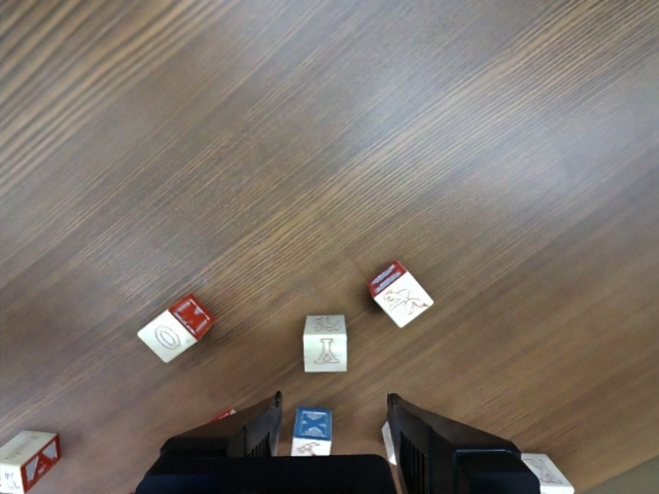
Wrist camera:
For this image, determine the depth of point (343,28).
~6.4 inches
I'm checking: point (640,236) further than 4.6 inches from the camera?
yes
Camera distance of the cube @ (332,340)?
~6.9 inches
Does point (579,306) fall at a range of less than 3.4 inches from the camera?
no
